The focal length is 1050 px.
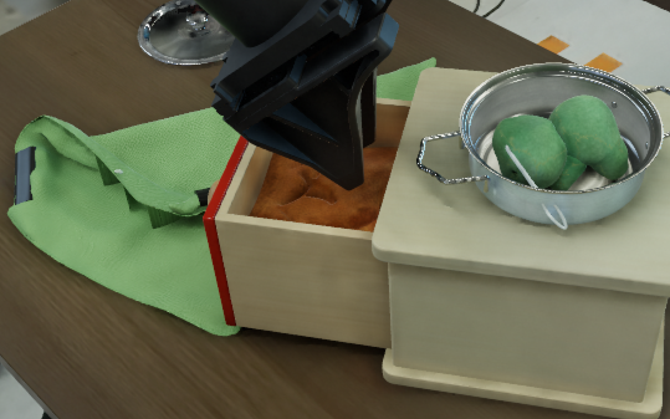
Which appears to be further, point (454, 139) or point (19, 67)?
point (19, 67)

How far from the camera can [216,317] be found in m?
0.622

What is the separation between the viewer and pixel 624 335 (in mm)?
519

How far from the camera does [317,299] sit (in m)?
0.575

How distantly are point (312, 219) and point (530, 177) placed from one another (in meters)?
0.125

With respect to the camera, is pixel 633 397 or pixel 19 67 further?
pixel 19 67

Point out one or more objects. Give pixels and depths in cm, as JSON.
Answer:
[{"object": "green toy", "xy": [599, 142], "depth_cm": 51.4}]

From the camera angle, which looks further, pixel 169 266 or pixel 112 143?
pixel 112 143

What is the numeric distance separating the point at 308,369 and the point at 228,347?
5.1cm

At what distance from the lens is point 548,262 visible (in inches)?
19.45

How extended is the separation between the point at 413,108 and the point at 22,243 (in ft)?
0.910

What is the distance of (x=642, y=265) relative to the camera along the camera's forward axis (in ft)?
1.604

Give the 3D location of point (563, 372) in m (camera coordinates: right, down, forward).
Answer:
(0.120, 0.085, 0.551)

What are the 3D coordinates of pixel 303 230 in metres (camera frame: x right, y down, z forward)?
(-0.016, 0.011, 0.539)

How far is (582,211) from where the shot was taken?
500 millimetres

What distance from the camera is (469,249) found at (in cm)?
50.4

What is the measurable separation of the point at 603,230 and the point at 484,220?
5.7cm

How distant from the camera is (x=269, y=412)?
1.894 ft
